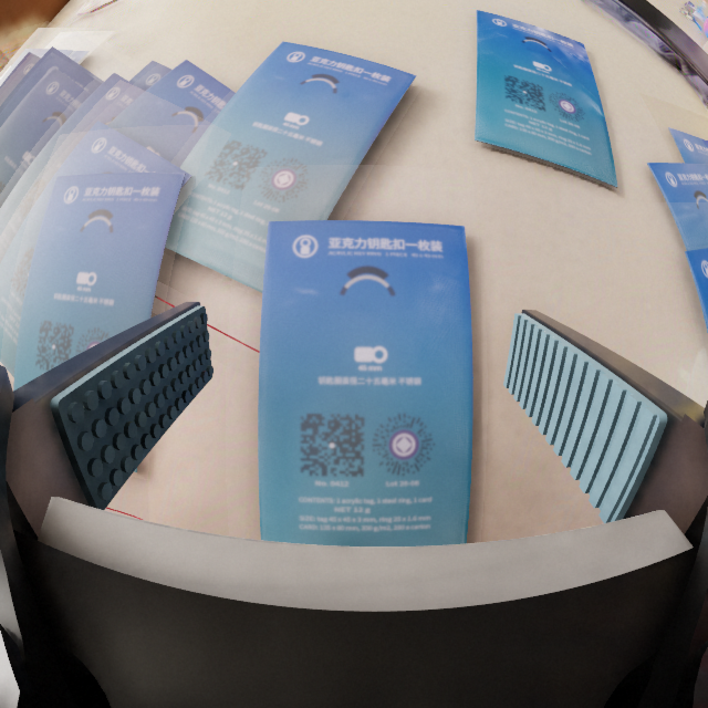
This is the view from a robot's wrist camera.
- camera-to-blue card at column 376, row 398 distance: 131 mm
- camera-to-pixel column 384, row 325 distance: 134 mm
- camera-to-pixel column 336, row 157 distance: 143 mm
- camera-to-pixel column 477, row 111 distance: 146 mm
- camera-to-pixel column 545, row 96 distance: 147 mm
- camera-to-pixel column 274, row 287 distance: 135 mm
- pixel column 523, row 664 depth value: 13 mm
